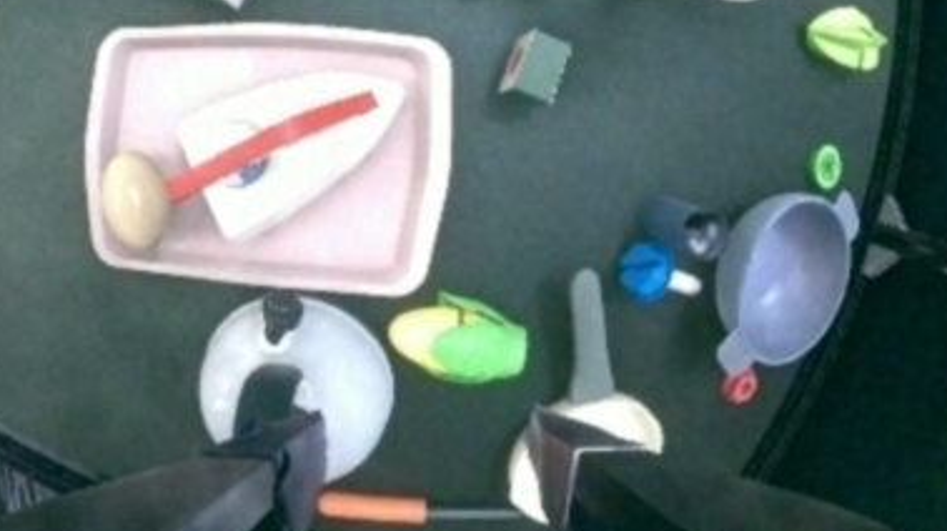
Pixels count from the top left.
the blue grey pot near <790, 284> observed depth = 30.7cm
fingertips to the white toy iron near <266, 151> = 13.8cm
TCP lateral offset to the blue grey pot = Right 29.1cm
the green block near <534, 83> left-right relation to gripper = Right
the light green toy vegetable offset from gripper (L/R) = Right 31.9cm
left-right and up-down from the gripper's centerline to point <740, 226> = Right 20.8cm, then up 0.4cm
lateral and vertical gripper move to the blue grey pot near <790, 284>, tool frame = Right 29.1cm, then down 4.7cm
